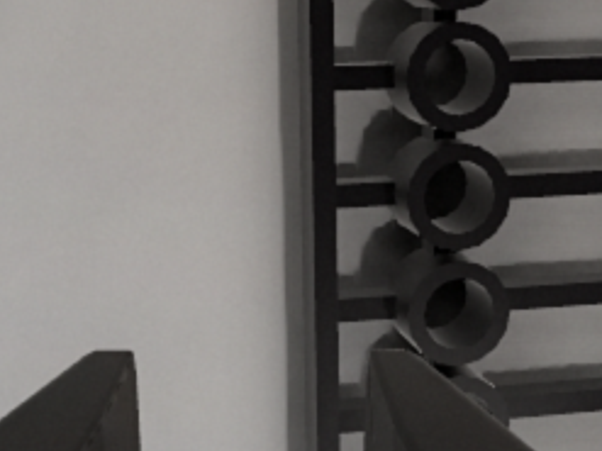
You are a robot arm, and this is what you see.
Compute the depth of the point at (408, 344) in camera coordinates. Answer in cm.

17.7 cm

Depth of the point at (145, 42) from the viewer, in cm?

16.2 cm

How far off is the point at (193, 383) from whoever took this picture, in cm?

17.1 cm

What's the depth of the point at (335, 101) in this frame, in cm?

16.9 cm

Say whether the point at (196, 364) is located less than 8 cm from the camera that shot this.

no

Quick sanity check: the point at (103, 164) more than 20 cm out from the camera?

no

